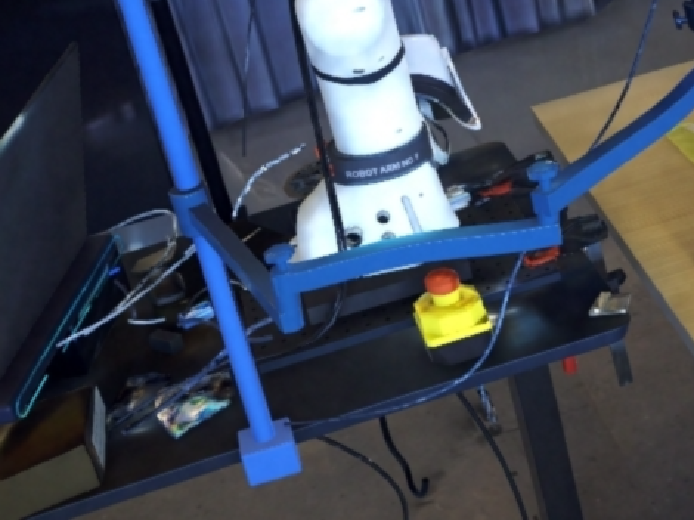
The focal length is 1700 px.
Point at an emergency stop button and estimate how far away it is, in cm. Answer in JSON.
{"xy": [455, 310], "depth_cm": 193.1}
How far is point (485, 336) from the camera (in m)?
1.947
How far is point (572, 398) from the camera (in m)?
3.284
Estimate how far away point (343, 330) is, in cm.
205.7
